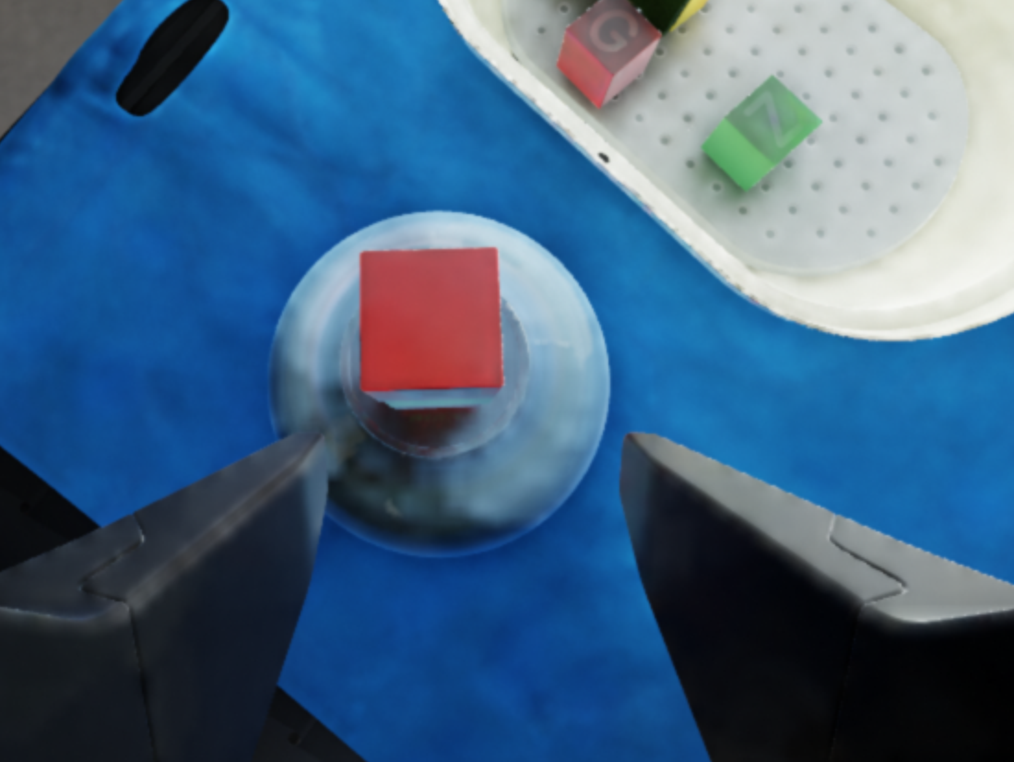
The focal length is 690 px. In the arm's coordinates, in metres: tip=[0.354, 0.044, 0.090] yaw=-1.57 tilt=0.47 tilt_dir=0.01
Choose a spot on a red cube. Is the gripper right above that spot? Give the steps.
Red cube: pixel (441, 334)
Spot straight below the gripper: (463, 459)
Gap right in the image ≈ -0.006 m
Gap up in the image ≈ 0.026 m
Image right, in the arm's axes = (cos(yaw), sin(yaw)) = (cos(-1.57), sin(-1.57)) = (0.001, -1.000)
Image up, in the arm's axes = (-sin(yaw), cos(yaw)) = (1.000, 0.001)
Move = gap right * image right + gap up * image up = -0.006 * (0.001, -1.000) + 0.026 * (1.000, 0.001) = (0.026, 0.006) m
New position = tip + move = (0.354, 0.044) + (0.026, 0.006) = (0.380, 0.050) m
Distance to move = sqrt(0.026^2 + 0.006^2) = 0.027 m
Lined up (within 0.02 m)? 0.027 >= 0.02, so no
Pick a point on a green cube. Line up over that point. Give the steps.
Green cube: pixel (766, 142)
Spot straight below the gripper: (463, 459)
Gap right in the image ≈ 0.125 m
Gap up in the image ≈ 0.128 m
Image right, in the arm's axes = (cos(yaw), sin(yaw)) = (cos(-1.57), sin(-1.57)) = (0.001, -1.000)
Image up, in the arm's axes = (-sin(yaw), cos(yaw)) = (1.000, 0.001)
Move = gap right * image right + gap up * image up = 0.125 * (0.001, -1.000) + 0.128 * (1.000, 0.001) = (0.128, -0.125) m
New position = tip + move = (0.354, 0.044) + (0.128, -0.125) = (0.482, -0.081) m
Distance to move = sqrt(0.128^2 + (-0.125)^2) = 0.179 m
Already lined up (within 0.02 m)? 0.179 >= 0.02, so no
